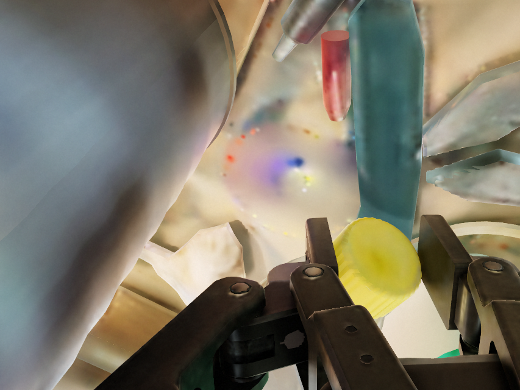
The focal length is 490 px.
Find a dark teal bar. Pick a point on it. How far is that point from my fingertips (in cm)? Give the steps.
Where the fingertips would meet: at (371, 240), depth ≈ 17.0 cm
Dark teal bar: at (394, 92), depth ≈ 16.2 cm
Ahead = object depth - fingertip depth = 16.2 - 17.0 = -0.8 cm
Right of the fingertips ≈ 0.7 cm
Down from the fingertips ≈ -5.0 cm
Total distance = sqrt(ahead^2 + right^2 + down^2) = sqrt((-0.8)^2 + 0.7^2 + (-5.0)^2) = 5.1 cm
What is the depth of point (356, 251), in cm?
15.9
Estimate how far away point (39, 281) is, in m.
0.08
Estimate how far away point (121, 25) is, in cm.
11.0
